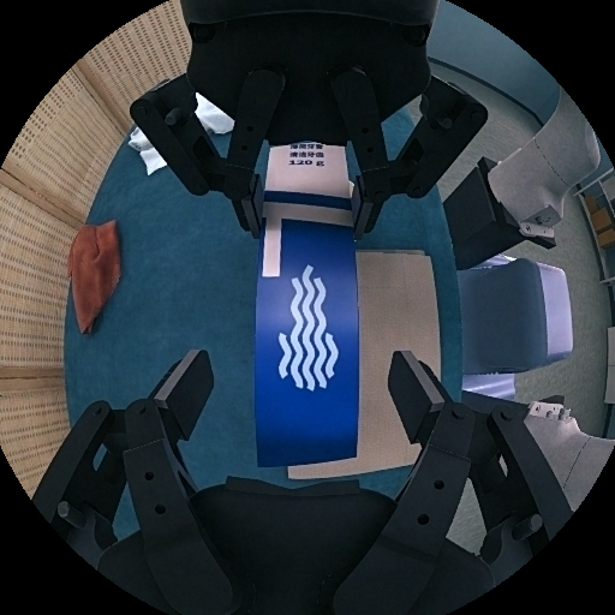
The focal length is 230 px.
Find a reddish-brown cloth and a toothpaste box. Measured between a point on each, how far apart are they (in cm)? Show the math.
Reddish-brown cloth: pixel (90, 261), depth ≈ 24.6 cm
Toothpaste box: pixel (326, 347), depth ≈ 11.6 cm
Offset in the image plane ≈ 36.1 cm
Depth offset = 24.6 - 11.6 = 13.0 cm
Distance = √(offset in the image plane² + depth offset²) = √(36.1² + 13.0²) = 38.4 cm
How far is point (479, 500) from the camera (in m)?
0.041
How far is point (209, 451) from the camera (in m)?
0.254
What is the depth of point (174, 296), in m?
0.286
